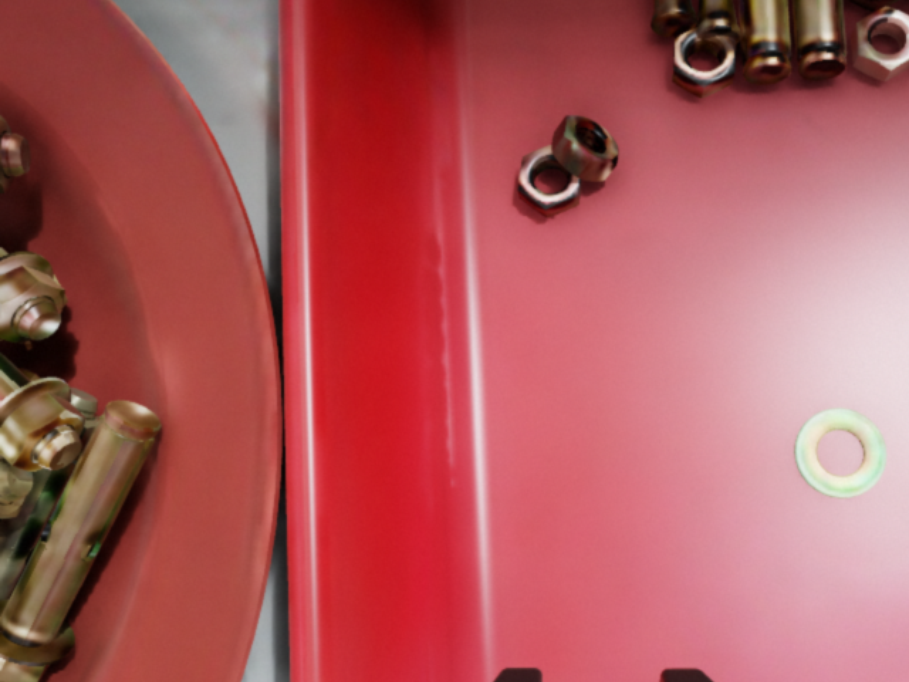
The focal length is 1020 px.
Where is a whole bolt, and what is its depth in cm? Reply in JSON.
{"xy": [61, 559], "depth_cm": 16.8}
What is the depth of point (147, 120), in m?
0.17
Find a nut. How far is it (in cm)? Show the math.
Pixel: (717, 80)
Edge pixels: (673, 61), (735, 64)
Apparent size = sqrt((735 - 673)**2 + (64 - 61)**2) = 62 px
Actual size ~ 1.2 cm
Distance from the camera = focal length * actual size / apparent size = 1020 * 1.2 / 62 = 19.7 cm
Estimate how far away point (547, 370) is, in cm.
19.1
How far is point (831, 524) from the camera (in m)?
0.18
